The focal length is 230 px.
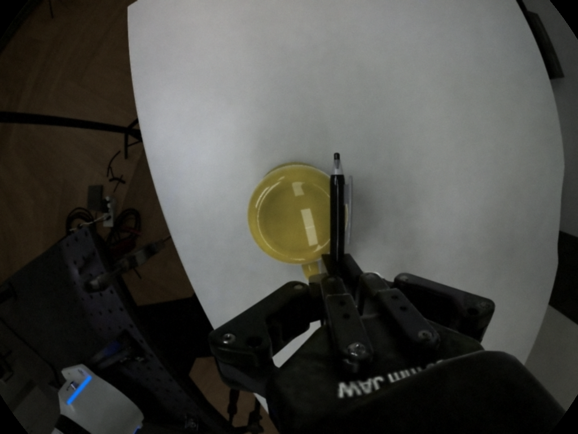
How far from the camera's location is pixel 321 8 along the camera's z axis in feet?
0.72

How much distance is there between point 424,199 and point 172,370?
1.529ft

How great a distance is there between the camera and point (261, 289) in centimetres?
30.0

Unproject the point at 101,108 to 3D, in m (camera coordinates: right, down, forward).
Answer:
(-1.022, -0.594, 0.889)

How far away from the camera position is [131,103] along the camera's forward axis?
2.934 feet

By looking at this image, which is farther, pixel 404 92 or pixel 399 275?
pixel 404 92

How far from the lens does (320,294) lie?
0.381ft

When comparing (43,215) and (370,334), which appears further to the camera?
(43,215)

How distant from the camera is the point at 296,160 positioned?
0.26 meters

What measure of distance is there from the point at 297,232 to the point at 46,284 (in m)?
0.49

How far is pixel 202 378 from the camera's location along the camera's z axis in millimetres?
1261

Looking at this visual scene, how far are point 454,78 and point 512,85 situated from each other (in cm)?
16.0

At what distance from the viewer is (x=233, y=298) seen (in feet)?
1.00

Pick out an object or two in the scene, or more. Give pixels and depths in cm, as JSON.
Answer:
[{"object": "black pen", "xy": [345, 191], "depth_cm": 14.6}, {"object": "white power strip", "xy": [110, 203], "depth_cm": 95.0}]

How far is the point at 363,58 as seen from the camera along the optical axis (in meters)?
0.23

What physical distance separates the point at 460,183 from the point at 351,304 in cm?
29.4

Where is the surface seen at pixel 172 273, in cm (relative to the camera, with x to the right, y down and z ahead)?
(-60.4, 29.4, 108.4)

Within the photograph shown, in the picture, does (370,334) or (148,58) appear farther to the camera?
(148,58)
